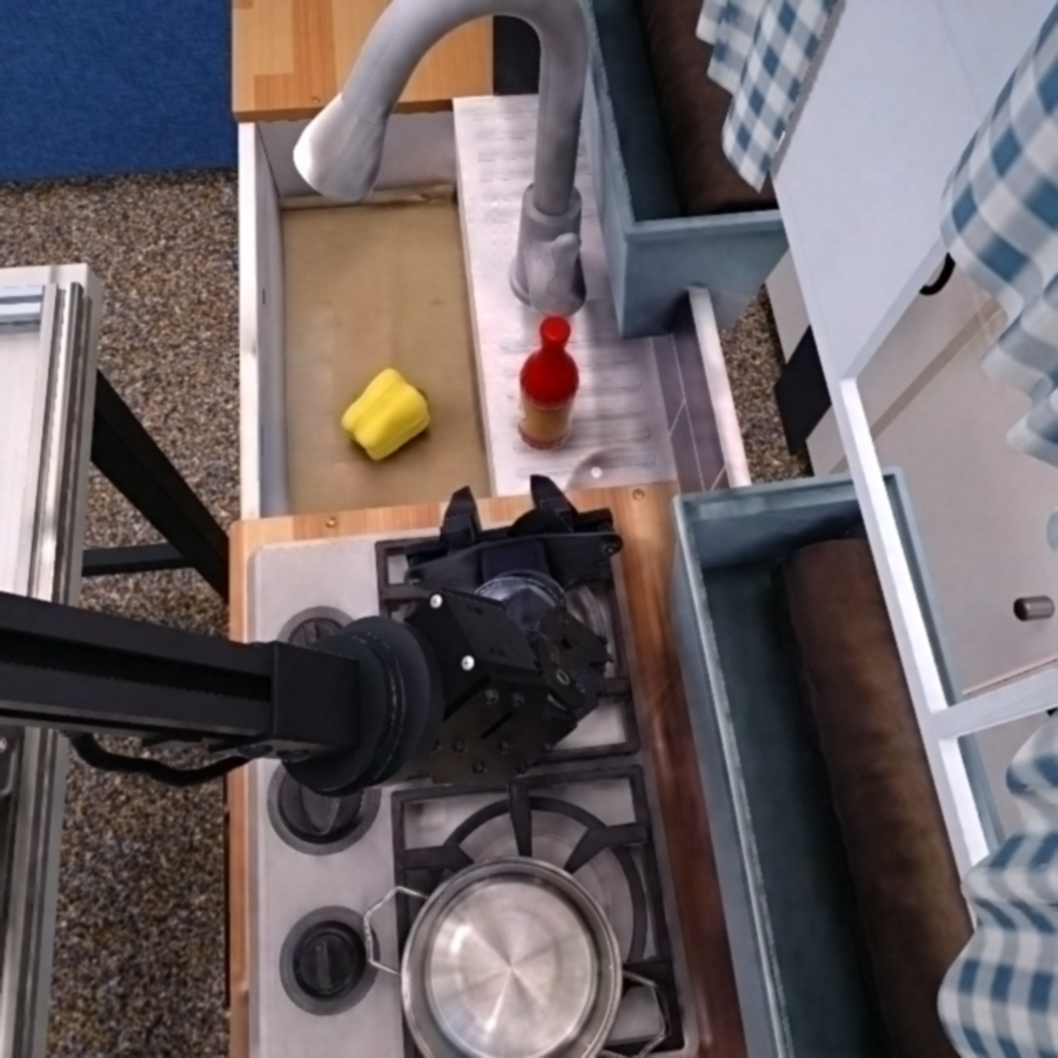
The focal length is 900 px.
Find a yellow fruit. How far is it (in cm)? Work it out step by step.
Position in the image: (393, 398)
Opposite edges: (359, 444), (415, 388)
Size in pixels = sqrt((415 - 359)^2 + (444 - 388)^2) = 79 px
Physical size ≈ 5.5 cm
Distance from the camera = focal length * physical size / size in pixels = 900 * 5.5 / 79 = 62.7 cm
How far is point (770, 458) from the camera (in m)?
1.163
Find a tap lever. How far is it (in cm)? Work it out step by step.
Position in the image: (565, 298)
Opposite edges: (527, 279), (583, 273)
Size in pixels = sqrt((583 - 527)^2 + (279 - 273)^2) = 56 px
Physical size ≈ 3.5 cm
Distance from the camera = focal length * physical size / size in pixels = 900 * 3.5 / 56 = 56.2 cm
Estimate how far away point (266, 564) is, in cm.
51.9
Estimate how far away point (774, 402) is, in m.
1.193
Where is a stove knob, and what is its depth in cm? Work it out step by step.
Position in the image: (331, 951)
Opposite edges: (296, 945), (360, 977)
Size in pixels = sqrt((360 - 296)^2 + (977 - 945)^2) = 72 px
Physical size ≈ 3.5 cm
Distance from the camera = focal length * physical size / size in pixels = 900 * 3.5 / 72 = 43.8 cm
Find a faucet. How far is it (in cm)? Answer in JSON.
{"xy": [340, 131], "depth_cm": 42.3}
